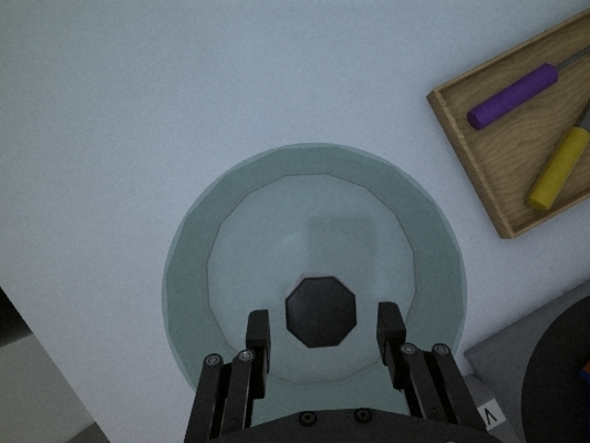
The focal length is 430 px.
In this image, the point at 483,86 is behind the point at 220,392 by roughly 15.8cm.
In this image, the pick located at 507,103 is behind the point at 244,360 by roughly 14.5cm.
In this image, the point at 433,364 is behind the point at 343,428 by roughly 2.7cm.
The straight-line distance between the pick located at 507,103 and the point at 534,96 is 3.4cm.
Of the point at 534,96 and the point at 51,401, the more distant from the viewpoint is the point at 51,401.
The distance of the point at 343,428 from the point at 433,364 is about 4.5cm.
